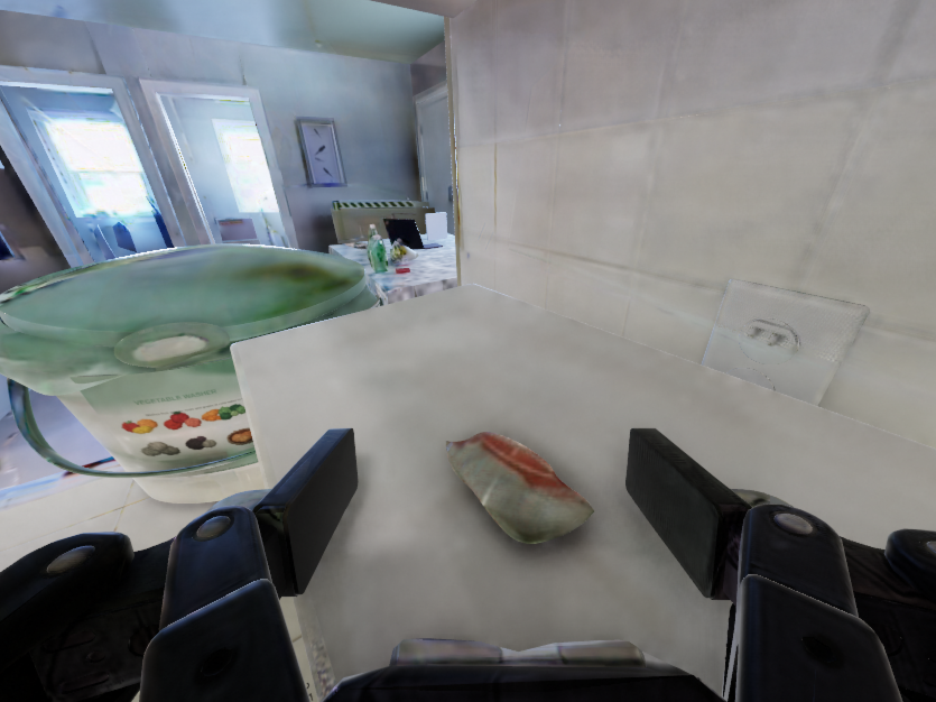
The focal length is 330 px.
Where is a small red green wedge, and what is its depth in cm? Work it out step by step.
Location: (502, 486)
Endpoints: (486, 510), (540, 457)
Apparent size = sqrt((540 - 486)**2 + (510 - 457)**2) = 76 px
Real size ~ 2.6 cm
Distance = focal length * real size / apparent size = 330 * 2.6 / 76 = 11.3 cm
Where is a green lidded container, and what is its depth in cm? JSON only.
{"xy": [19, 362], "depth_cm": 25.9}
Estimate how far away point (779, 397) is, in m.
0.164
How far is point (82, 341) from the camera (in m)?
0.260
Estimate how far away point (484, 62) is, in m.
0.395
